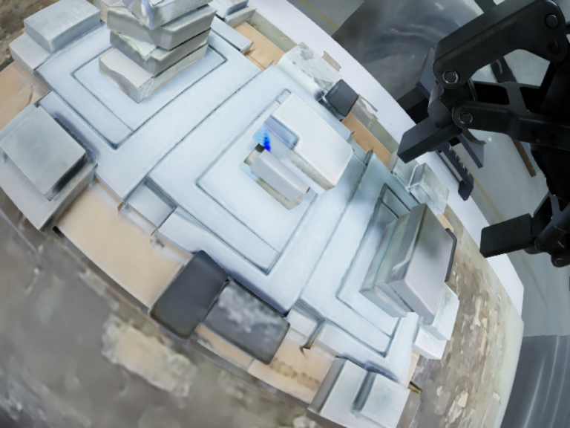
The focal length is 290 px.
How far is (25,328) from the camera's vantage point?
0.136 metres

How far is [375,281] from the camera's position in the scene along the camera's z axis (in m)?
0.230

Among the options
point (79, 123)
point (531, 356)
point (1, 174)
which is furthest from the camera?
point (531, 356)

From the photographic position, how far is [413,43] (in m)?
0.942

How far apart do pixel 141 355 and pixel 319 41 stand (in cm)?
44.2

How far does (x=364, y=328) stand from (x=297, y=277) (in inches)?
3.18

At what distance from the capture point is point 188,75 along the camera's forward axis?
0.715 ft

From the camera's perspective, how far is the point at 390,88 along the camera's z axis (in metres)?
1.237

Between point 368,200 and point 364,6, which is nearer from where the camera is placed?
point 368,200

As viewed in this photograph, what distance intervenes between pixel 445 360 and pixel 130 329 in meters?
0.378

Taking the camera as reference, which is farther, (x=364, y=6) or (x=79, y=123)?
(x=364, y=6)

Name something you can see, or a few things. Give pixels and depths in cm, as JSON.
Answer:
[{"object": "small white block", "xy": [308, 157], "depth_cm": 17.9}, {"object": "grey block", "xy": [423, 251], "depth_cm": 21.7}, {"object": "black handle", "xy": [465, 183], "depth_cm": 43.1}]

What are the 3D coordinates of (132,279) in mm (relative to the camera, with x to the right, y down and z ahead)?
(-102, 44, 173)

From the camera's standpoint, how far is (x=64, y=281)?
161 mm

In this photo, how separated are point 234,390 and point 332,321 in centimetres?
9.6

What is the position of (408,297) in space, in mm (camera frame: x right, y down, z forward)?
(97, 66, 208)

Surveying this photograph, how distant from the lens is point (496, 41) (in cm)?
7.0

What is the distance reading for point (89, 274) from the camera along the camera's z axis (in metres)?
0.172
